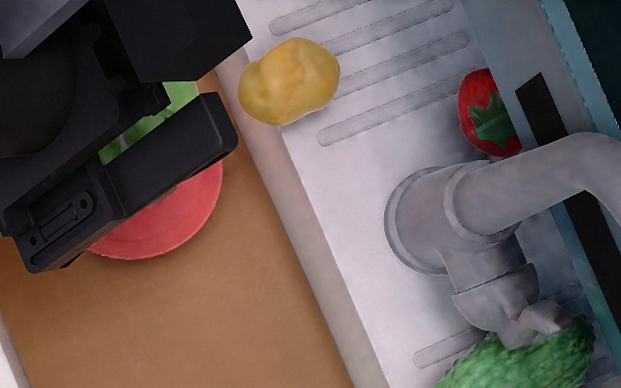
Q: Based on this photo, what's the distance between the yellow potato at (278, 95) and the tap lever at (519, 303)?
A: 13.3 cm
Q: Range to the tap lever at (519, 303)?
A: 51.8 cm
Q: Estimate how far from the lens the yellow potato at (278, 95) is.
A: 54.5 cm
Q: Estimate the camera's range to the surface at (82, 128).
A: 42.4 cm
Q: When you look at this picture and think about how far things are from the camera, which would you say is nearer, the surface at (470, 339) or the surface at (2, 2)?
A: The surface at (2, 2)
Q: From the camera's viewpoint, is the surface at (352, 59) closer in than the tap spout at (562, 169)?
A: Nope
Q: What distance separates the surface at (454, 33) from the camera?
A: 59.2 cm
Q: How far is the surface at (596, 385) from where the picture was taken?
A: 57.9 cm
